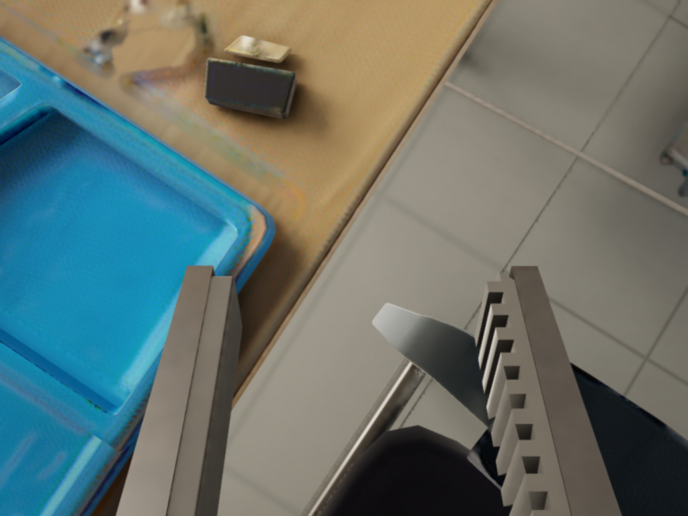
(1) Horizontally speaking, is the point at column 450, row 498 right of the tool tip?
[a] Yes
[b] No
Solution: a
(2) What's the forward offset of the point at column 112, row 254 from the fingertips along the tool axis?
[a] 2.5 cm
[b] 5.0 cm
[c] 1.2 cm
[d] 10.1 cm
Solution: a
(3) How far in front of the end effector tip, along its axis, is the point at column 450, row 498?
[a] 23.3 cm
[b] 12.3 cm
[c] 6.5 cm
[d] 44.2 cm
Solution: b
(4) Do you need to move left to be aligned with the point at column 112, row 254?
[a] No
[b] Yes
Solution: b
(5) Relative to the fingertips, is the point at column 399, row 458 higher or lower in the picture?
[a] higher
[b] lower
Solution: b
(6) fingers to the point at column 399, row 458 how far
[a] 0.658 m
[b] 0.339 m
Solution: b
